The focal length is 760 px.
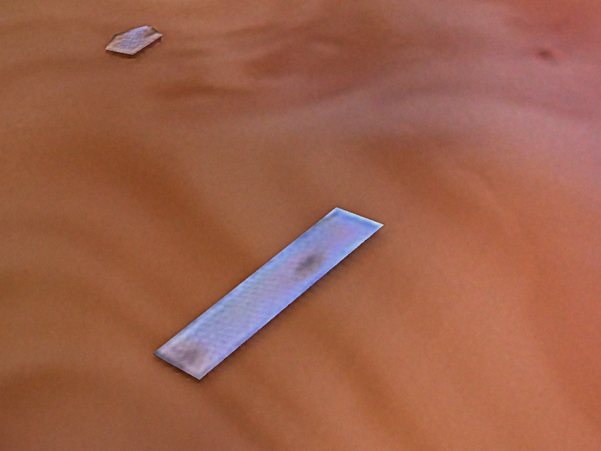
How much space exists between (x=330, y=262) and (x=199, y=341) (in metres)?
0.03

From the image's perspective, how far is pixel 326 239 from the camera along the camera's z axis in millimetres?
173

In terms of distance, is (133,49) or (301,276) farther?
(133,49)

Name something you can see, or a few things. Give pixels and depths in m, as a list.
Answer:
- white tape strip (268, 280): 0.167 m

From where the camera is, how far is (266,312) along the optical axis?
0.526ft

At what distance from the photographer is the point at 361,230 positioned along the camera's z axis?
0.568 feet

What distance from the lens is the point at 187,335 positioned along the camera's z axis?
15.9 cm

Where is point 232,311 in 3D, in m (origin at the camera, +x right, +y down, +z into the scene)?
(-0.014, 0.018, 0.162)

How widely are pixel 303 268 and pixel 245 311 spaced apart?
16mm

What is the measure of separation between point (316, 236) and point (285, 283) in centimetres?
1.5

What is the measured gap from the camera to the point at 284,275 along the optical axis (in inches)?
6.57

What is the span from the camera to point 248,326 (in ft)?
0.52

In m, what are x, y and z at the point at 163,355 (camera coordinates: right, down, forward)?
(-0.028, 0.027, 0.156)

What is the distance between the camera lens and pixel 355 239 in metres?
0.17

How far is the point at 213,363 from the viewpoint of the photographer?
0.15 meters

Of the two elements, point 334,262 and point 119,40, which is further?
point 119,40
